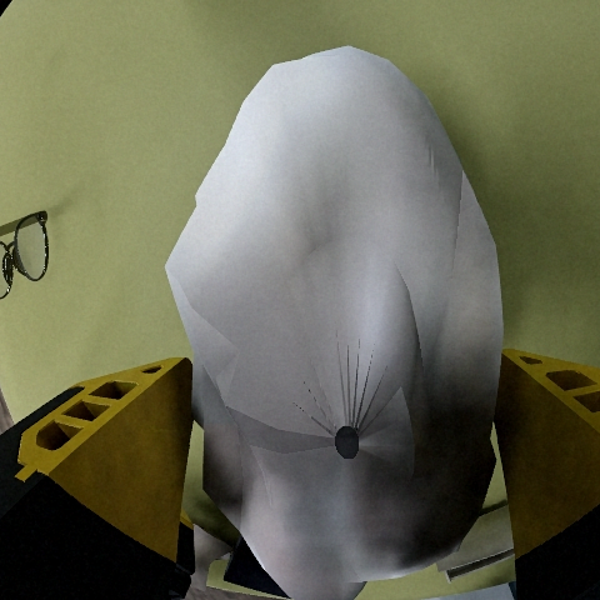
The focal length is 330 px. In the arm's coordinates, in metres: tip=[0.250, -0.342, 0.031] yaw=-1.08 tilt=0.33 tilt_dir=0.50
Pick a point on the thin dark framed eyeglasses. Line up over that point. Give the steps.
Thin dark framed eyeglasses: pixel (0, 278)
Spot straight below the gripper: (339, 340)
Error right in the image ~ -0.307 m
Error up in the image ~ 0.029 m
Image right, in the arm's axes = (cos(yaw), sin(yaw)) = (cos(-1.08), sin(-1.08)) = (0.471, -0.882)
Image up, in the arm's axes = (-sin(yaw), cos(yaw)) = (0.882, 0.471)
Move = error right * image right + error up * image up = -0.307 * (0.471, -0.882) + 0.029 * (0.882, 0.471) = (-0.119, 0.284) m
New position = tip + move = (0.250, -0.342) + (-0.119, 0.284) = (0.131, -0.058) m
Length of the move = sqrt((-0.119)**2 + 0.284**2) = 0.308 m
Lined up already (within 0.02 m)? 0.308 >= 0.02, so no
